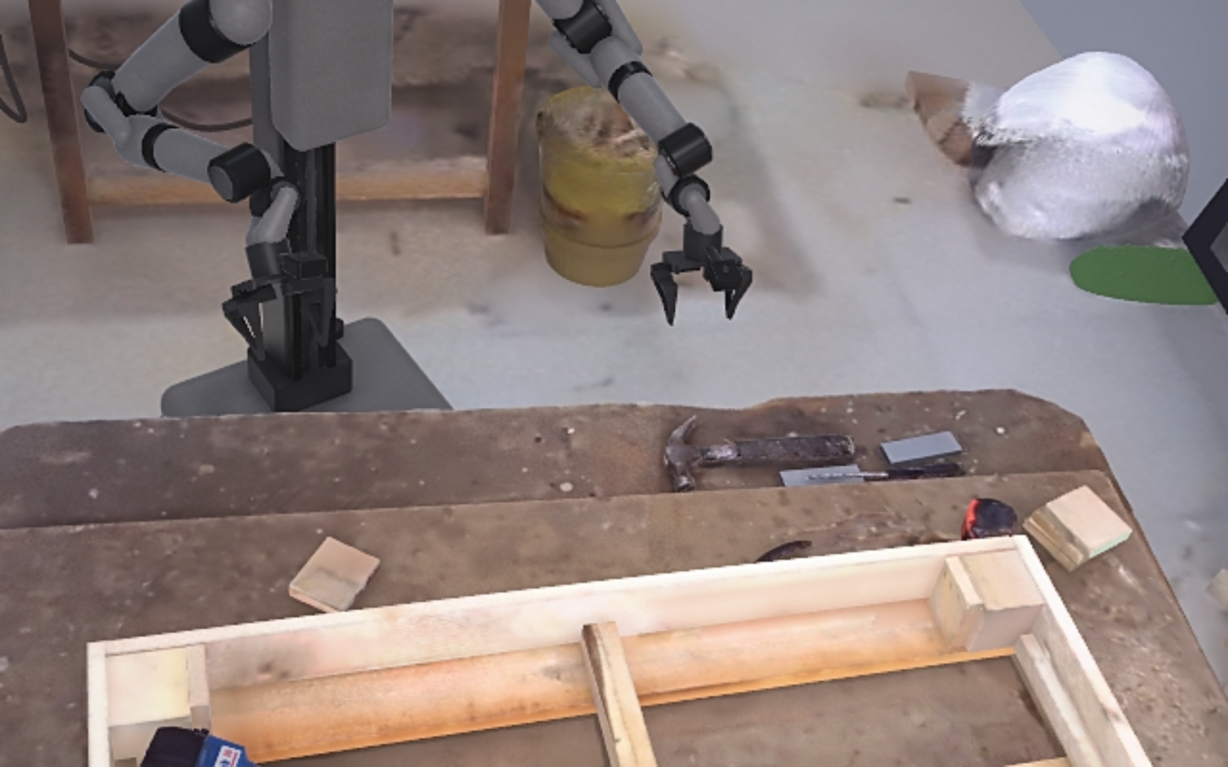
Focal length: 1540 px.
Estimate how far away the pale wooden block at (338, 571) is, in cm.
188.7
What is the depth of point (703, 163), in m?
2.15
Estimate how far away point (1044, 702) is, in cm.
171.7
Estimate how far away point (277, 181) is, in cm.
200.4
